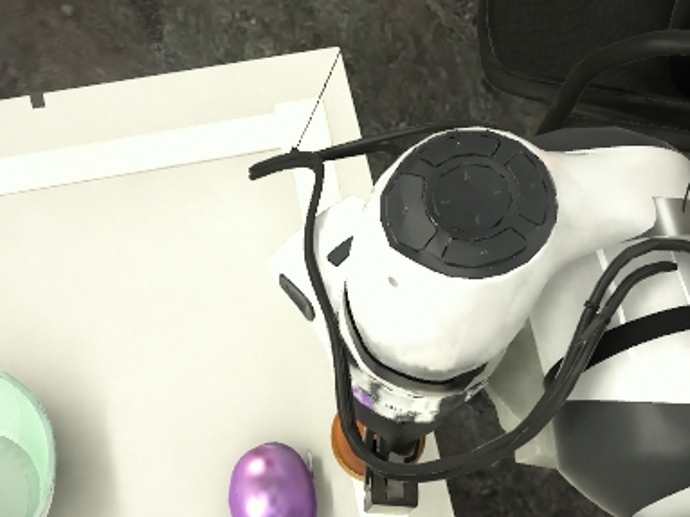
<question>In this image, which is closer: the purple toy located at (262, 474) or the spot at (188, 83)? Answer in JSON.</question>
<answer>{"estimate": "purple toy located at (262, 474)"}</answer>
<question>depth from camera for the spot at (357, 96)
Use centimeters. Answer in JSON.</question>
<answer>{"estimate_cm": 190.8}</answer>
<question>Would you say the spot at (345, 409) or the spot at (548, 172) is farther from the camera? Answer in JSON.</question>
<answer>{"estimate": "spot at (345, 409)"}</answer>
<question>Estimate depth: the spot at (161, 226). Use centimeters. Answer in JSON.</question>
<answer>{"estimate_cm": 92.4}</answer>
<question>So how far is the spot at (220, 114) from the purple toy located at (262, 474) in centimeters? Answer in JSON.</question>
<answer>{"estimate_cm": 33.7}</answer>
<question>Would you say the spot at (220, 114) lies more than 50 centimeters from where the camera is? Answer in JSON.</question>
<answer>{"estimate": true}</answer>
